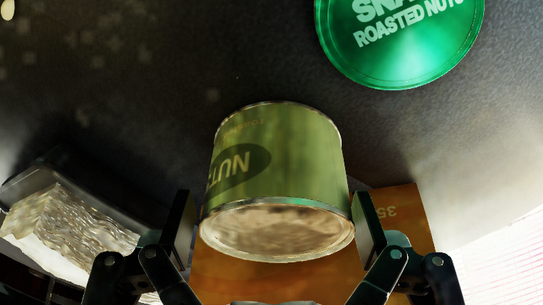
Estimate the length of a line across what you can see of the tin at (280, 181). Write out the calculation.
Physical size: about 7.2 cm
Edge pixels: (207, 181), (347, 181)
Size in pixels = 347 - 207 = 140 px
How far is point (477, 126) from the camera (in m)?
0.170
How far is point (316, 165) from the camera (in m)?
0.135
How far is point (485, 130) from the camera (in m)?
0.173
